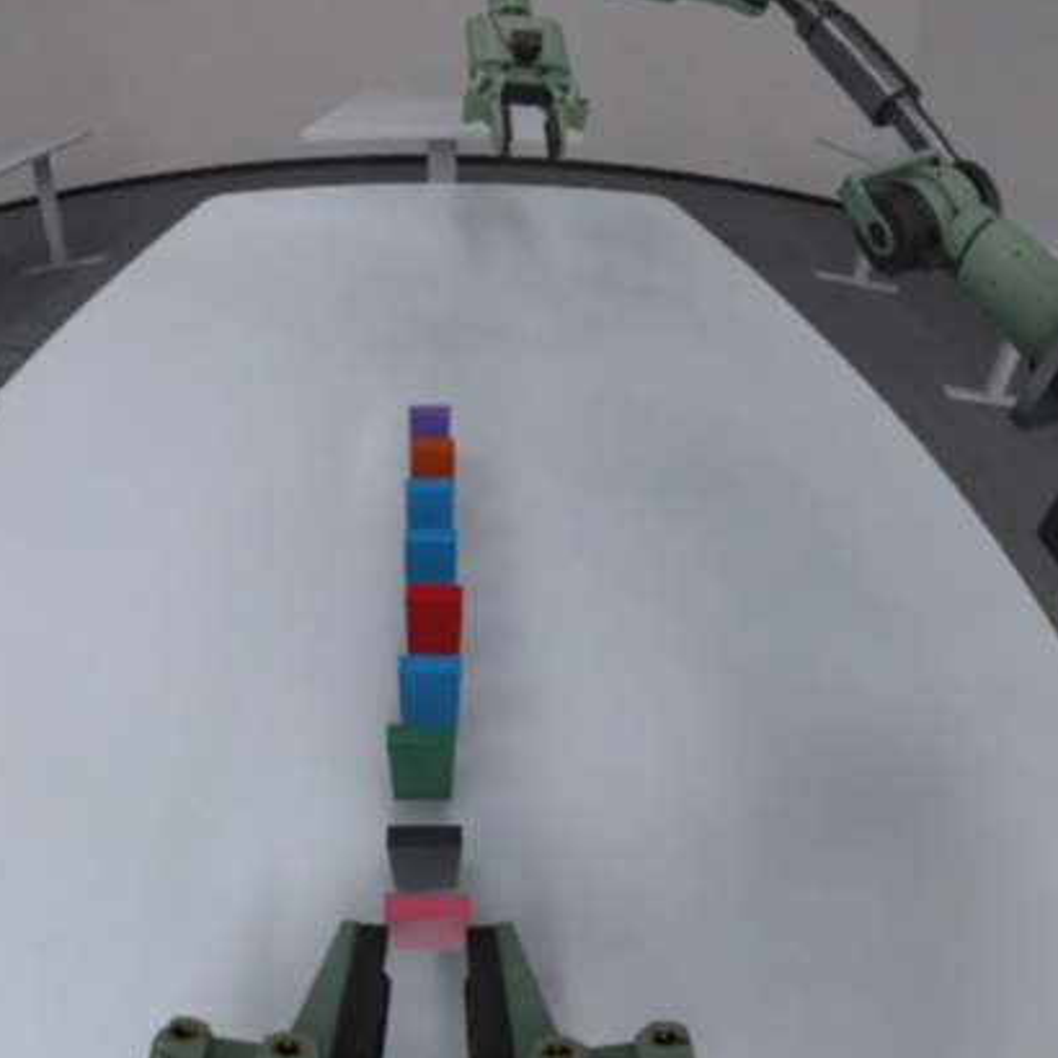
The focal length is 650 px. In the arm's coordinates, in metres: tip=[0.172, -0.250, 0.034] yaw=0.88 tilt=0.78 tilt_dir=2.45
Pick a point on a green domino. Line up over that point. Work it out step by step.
Green domino: at (429, 775)
Where the gripper would land: (428, 981)
Gap right in the image ~ 0.000 m
Gap up in the image ~ 0.065 m
Image right, in the arm's axes = (cos(yaw), sin(yaw)) = (cos(0.88), sin(0.88)) = (0.637, 0.771)
Image up, in the arm's axes = (-sin(yaw), cos(yaw)) = (-0.771, 0.637)
Move = gap right * image right + gap up * image up = 0.000 * (0.637, 0.771) + 0.065 * (-0.771, 0.637) = (-0.050, 0.041) m
Target = tip + move = (0.172, -0.250) + (-0.050, 0.041) = (0.122, -0.209) m
Distance to move = sqrt((-0.050)**2 + 0.041**2) = 0.065 m
Lined up before the move (within 0.02 m)? 0.065 >= 0.02, so no
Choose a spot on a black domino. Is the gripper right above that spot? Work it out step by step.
Black domino: at (434, 858)
Where the gripper would land: (428, 981)
Gap right in the image ~ 0.002 m
Gap up in the image ~ 0.032 m
Image right, in the arm's axes = (cos(yaw), sin(yaw)) = (cos(0.88), sin(0.88)) = (0.637, 0.771)
Image up, in the arm's axes = (-sin(yaw), cos(yaw)) = (-0.771, 0.637)
Move = gap right * image right + gap up * image up = 0.002 * (0.637, 0.771) + 0.032 * (-0.771, 0.637) = (-0.023, 0.022) m
Target = tip + move = (0.172, -0.250) + (-0.023, 0.022) = (0.149, -0.228) m
Distance to move = sqrt((-0.023)**2 + 0.022**2) = 0.032 m
Lined up (within 0.02 m)? 0.032 >= 0.02, so no
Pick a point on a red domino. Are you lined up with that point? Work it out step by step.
Red domino: at (421, 605)
Where the gripper would land: (428, 981)
Gap right in the image ~ -0.003 m
Gap up in the image ~ 0.123 m
Image right, in the arm's axes = (cos(yaw), sin(yaw)) = (cos(0.88), sin(0.88)) = (0.637, 0.771)
Image up, in the arm's axes = (-sin(yaw), cos(yaw)) = (-0.771, 0.637)
Move = gap right * image right + gap up * image up = -0.003 * (0.637, 0.771) + 0.123 * (-0.771, 0.637) = (-0.097, 0.076) m
Target = tip + move = (0.172, -0.250) + (-0.097, 0.076) = (0.075, -0.174) m
Distance to move = sqrt((-0.097)**2 + 0.076**2) = 0.123 m
Lined up (within 0.02 m)? 0.123 >= 0.02, so no
